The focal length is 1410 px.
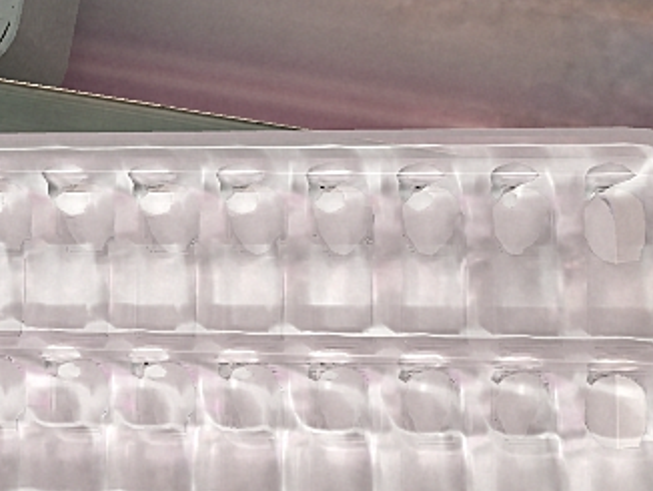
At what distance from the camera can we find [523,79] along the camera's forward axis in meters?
1.271

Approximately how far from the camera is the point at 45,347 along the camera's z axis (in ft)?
1.242

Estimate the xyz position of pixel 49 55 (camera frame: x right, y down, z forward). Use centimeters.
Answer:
(-22.5, -15.5, 113.3)

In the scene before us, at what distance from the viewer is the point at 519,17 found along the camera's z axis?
127.4 centimetres

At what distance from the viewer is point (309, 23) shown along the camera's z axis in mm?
1275

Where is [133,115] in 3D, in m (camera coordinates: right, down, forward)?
(-0.068, -0.046, 0.497)

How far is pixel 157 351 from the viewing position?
378 mm

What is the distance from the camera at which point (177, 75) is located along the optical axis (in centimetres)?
127.3

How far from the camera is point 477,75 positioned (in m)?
1.271

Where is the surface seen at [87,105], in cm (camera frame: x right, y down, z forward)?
(-8.5, -5.0, 49.7)

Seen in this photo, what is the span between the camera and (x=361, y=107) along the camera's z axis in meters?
1.270

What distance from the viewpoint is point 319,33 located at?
1.274 m
